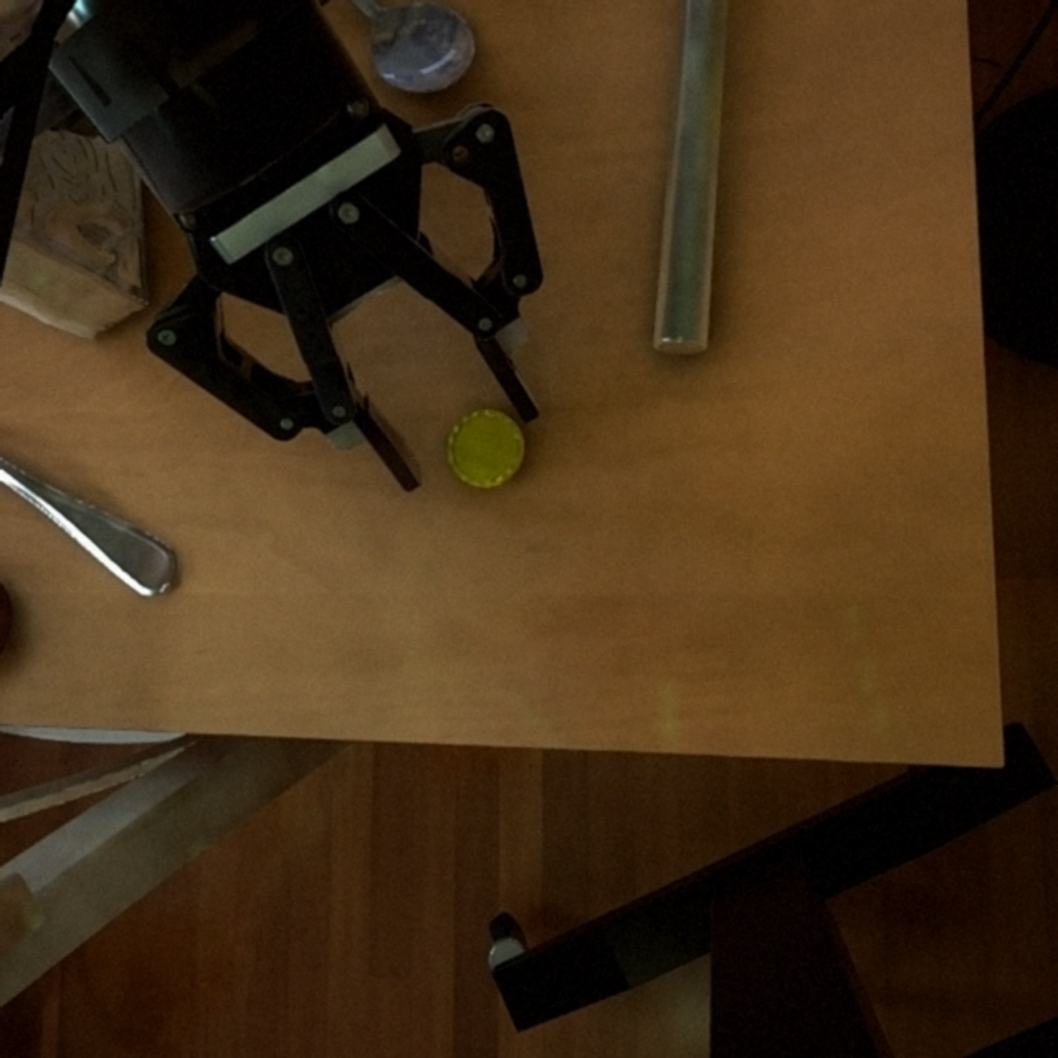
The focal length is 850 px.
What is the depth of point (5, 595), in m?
0.396
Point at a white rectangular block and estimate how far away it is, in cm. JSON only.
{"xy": [42, 205], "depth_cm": 34.1}
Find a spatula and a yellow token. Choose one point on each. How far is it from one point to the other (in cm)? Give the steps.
Spatula: at (680, 331), depth ≈ 32.5 cm
Yellow token: at (496, 452), depth ≈ 35.3 cm
Offset in the image plane ≈ 8.3 cm
Depth offset = 35.3 - 32.5 = 2.8 cm
Distance = √(offset in the image plane² + depth offset²) = √(8.3² + 2.8²) = 8.8 cm
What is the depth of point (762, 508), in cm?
33.3
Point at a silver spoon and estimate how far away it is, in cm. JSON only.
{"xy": [412, 32], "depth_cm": 38.6}
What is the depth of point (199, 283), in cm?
28.3
